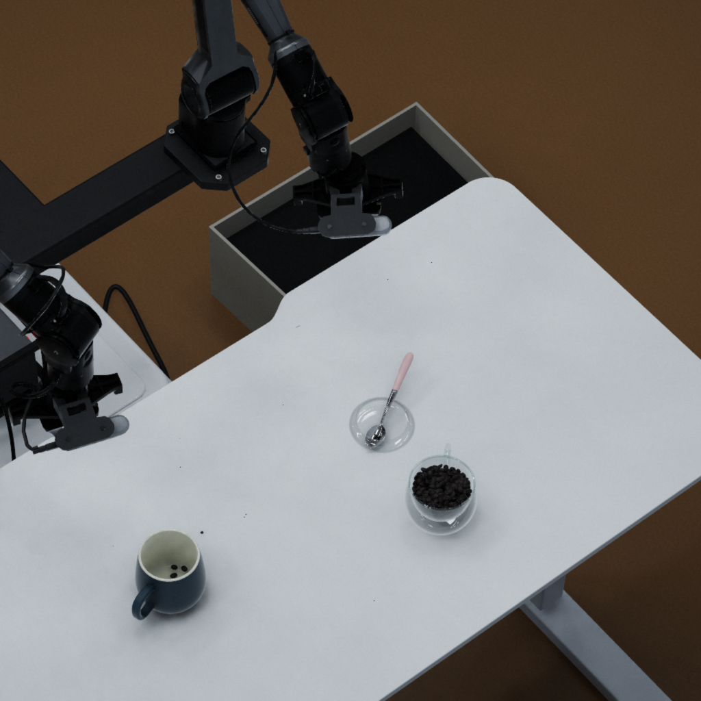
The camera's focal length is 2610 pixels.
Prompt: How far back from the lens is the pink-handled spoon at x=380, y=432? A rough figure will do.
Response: 3.6 m

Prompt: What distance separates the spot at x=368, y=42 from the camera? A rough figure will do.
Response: 5.1 m

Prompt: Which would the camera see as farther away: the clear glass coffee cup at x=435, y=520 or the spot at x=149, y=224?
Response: the spot at x=149, y=224

